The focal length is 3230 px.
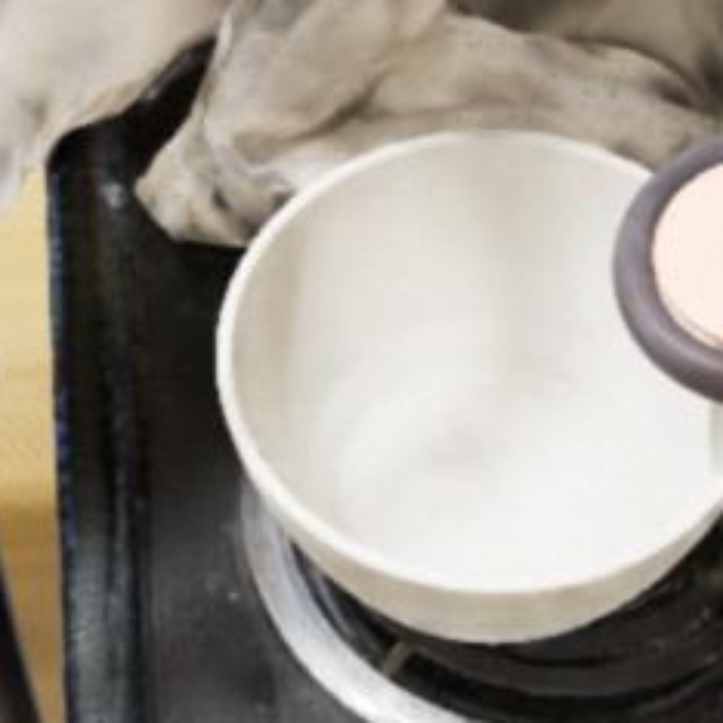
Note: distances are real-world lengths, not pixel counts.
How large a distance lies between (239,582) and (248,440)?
0.324 feet

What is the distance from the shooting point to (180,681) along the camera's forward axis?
96.4cm

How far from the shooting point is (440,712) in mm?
951

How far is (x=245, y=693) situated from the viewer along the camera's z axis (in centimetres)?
96.1

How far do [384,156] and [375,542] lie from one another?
0.378 ft

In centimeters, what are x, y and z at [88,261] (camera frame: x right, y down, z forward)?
(-8.8, -3.2, 103.8)

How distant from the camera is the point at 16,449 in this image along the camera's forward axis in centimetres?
207.8

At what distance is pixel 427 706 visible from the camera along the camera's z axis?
3.124 ft

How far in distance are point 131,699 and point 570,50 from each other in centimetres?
26.0

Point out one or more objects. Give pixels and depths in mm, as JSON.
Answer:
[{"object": "bowl", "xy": [471, 261], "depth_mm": 982}]

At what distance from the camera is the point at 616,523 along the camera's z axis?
0.97 meters

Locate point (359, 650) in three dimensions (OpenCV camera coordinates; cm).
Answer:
(0.0, 8.7, 97.2)

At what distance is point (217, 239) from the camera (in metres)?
1.03

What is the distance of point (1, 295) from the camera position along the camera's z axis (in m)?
2.15
